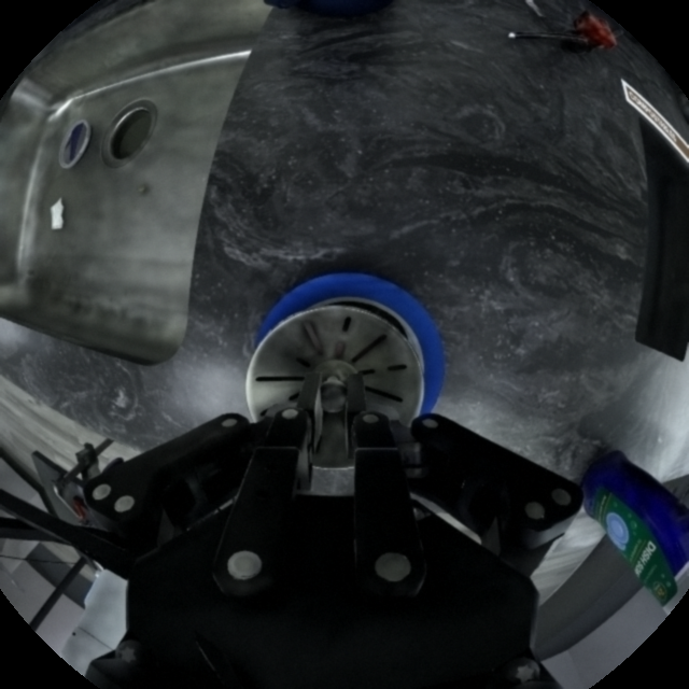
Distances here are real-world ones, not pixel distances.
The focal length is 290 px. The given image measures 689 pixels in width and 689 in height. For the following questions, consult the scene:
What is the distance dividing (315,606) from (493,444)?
0.06 meters

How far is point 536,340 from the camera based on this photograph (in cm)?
17.3

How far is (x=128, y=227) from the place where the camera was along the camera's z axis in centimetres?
30.0

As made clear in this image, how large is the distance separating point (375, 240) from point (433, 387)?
0.09 m

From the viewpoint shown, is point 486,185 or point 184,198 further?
point 184,198

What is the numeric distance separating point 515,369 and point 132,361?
283mm

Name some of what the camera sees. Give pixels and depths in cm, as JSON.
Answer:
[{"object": "cup lid", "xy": [70, 160], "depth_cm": 26.1}]

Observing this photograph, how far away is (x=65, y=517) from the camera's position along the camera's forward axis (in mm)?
369

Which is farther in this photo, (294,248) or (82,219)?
(82,219)

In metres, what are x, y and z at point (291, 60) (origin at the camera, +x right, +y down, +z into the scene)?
(-0.037, -0.197, 0.131)

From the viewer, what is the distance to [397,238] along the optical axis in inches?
6.34

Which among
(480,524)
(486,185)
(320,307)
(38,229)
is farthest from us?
(38,229)

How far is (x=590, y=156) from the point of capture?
13.7 centimetres

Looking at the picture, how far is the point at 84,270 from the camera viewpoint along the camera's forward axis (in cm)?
31.2

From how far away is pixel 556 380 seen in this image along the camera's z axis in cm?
17.9

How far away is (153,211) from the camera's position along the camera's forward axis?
0.29 meters

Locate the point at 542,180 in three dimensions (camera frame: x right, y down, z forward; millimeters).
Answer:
(137, -114, 147)

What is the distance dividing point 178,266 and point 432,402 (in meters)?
0.32
